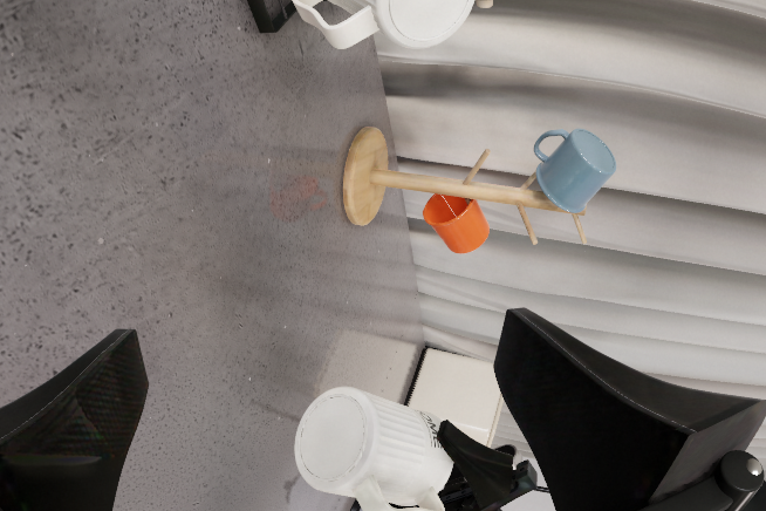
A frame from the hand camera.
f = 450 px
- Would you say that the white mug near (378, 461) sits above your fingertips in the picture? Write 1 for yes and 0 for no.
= 0
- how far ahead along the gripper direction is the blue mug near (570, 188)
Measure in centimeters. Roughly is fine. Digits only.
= 30
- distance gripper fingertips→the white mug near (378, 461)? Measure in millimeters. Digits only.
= 180
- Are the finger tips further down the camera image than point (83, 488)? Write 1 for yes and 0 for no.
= 0
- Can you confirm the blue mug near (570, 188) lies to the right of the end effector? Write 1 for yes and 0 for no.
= 1
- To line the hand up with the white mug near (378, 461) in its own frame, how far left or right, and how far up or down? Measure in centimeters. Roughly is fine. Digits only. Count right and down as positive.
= (3, 16)
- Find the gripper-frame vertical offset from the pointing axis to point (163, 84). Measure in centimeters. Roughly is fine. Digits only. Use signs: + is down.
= -6
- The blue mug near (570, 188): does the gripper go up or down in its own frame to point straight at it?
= down
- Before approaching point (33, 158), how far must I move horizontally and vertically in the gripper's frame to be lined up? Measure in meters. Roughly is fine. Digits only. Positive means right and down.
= (-0.14, -0.04)
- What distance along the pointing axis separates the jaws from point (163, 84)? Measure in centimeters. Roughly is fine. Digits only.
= 18
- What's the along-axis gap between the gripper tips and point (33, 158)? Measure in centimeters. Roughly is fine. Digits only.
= 10
